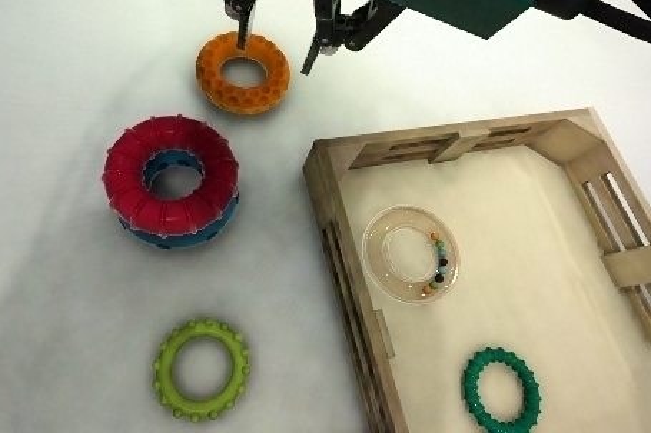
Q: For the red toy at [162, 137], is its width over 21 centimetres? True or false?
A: False
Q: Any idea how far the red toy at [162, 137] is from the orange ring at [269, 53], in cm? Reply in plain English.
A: The vector from the red toy at [162, 137] to the orange ring at [269, 53] has a length of 14.4 centimetres.
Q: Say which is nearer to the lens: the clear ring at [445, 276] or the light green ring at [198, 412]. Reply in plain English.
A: When the clear ring at [445, 276] and the light green ring at [198, 412] are compared by distance to the camera, the closer is the light green ring.
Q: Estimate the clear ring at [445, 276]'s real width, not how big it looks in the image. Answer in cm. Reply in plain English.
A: From the image, the width of the clear ring at [445, 276] is estimated at 8.2 centimetres.
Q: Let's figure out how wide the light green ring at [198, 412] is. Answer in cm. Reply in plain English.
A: Measured across, the light green ring at [198, 412] comes to 6.4 centimetres.
